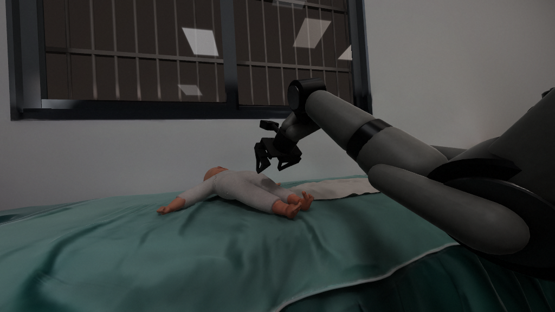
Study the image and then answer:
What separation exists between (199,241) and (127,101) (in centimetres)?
92.1

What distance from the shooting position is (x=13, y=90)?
700mm

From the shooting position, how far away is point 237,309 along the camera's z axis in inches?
10.16

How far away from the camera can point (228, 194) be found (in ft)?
1.473

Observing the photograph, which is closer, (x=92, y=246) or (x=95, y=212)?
(x=92, y=246)

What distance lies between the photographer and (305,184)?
2.205 feet

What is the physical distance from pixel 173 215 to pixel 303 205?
320mm

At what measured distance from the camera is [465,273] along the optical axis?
0.321 m

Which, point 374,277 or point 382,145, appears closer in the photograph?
point 382,145

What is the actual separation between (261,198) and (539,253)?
346mm

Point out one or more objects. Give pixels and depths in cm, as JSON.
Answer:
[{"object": "baby doll", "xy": [240, 189], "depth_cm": 42.2}]

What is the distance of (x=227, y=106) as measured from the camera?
3.009ft

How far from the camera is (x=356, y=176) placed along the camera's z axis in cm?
91.1

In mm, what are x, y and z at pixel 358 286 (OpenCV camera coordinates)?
(153, 248, 305)

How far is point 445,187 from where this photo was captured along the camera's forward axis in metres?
0.129

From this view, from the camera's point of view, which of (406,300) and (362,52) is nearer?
(406,300)

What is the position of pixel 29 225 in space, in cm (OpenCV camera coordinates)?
(-58.5, 16.4, 38.1)

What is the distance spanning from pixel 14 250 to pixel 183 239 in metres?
0.265
